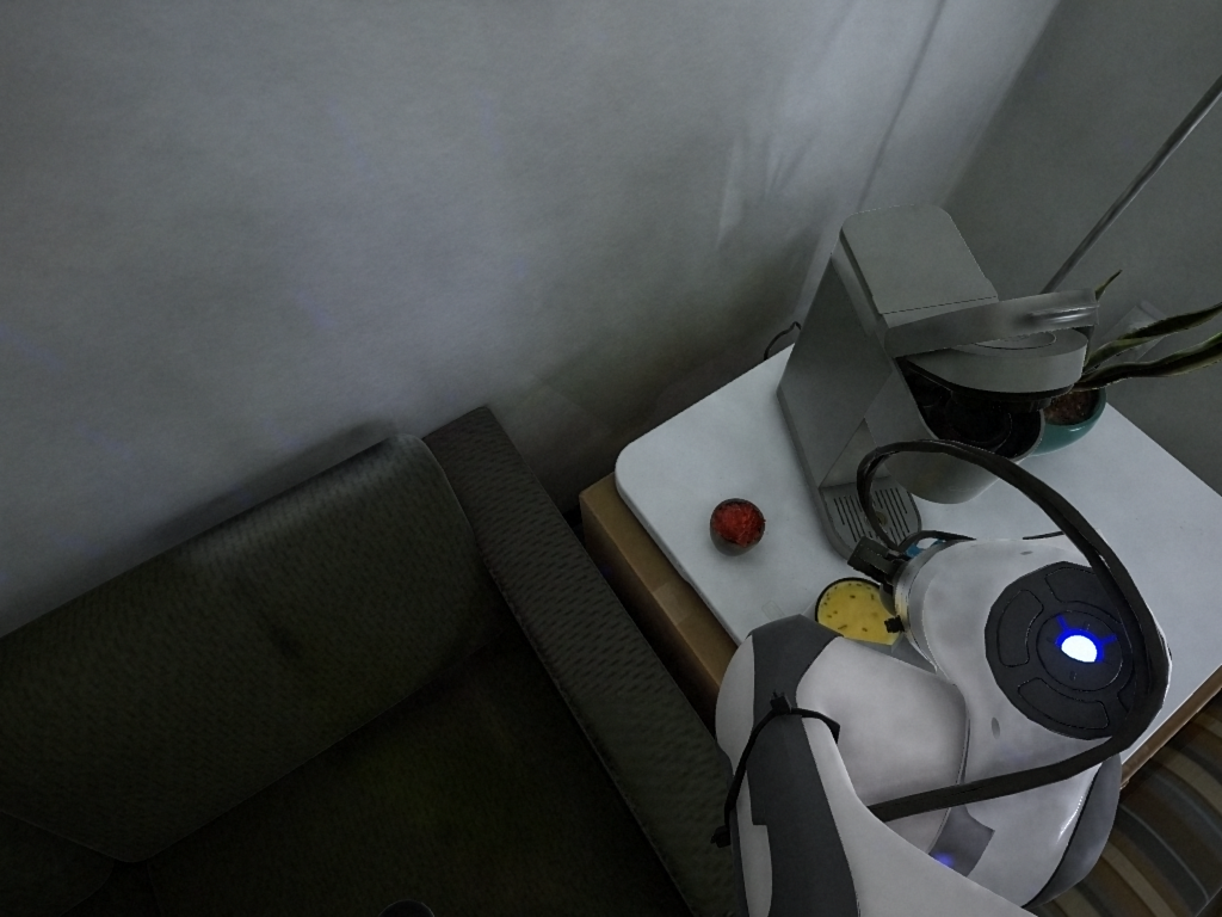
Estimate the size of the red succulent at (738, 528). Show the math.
Real size ≈ 6.6 cm
Edge pixels: (738, 498), (738, 556)
Size in the image = 556 - 498 = 58 px
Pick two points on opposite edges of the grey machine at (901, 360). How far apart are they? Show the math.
Real size ≈ 26.5 cm
Edge pixels: (803, 321), (1044, 417)
Size in the image = √((1044 - 803)² + (417 - 321)²) = 259 px
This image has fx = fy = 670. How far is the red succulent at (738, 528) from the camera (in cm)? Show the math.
Distance from the camera = focal length × real size / size in the image = 670 × 6.6 / 58 = 76.2 cm
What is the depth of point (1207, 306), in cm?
108.5
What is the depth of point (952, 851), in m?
0.308
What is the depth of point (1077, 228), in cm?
119.6
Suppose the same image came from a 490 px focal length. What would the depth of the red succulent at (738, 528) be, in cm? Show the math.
Distance from the camera = focal length × real size / size in the image = 490 × 6.6 / 58 = 55.8 cm
